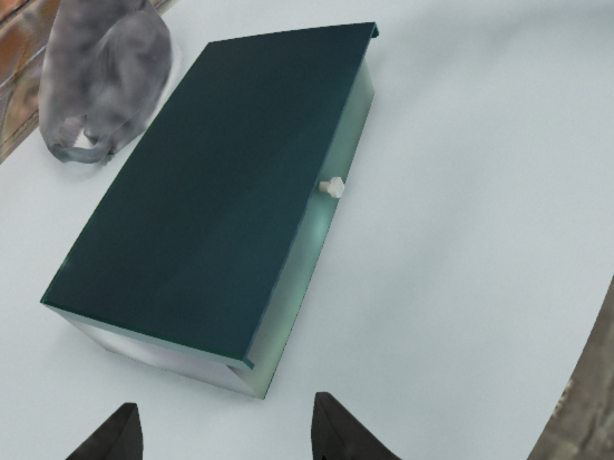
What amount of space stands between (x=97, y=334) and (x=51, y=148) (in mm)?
254

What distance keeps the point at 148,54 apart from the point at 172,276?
0.295m

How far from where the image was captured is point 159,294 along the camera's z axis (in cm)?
22.7

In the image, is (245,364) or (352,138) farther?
(352,138)

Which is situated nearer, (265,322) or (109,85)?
(265,322)

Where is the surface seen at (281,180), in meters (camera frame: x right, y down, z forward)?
(-0.013, -0.025, 0.249)

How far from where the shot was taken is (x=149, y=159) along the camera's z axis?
0.979ft

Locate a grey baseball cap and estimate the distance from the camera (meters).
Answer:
(111, 72), 0.416 meters

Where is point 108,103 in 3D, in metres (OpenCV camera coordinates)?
(-0.180, -0.118, 0.420)

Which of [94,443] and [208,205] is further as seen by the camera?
[208,205]

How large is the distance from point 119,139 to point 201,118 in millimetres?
160

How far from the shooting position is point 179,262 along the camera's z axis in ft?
0.775

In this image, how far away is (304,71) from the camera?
0.304 metres

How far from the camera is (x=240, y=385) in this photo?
236 mm

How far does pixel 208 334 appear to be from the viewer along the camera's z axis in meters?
0.205

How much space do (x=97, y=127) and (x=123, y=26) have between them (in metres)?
0.102

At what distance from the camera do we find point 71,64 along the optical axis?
44.4 cm

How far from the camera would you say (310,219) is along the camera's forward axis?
0.277 m

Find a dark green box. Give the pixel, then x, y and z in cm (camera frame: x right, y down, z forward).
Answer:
[230,182], at (-4.1, -2.6, 26.1)
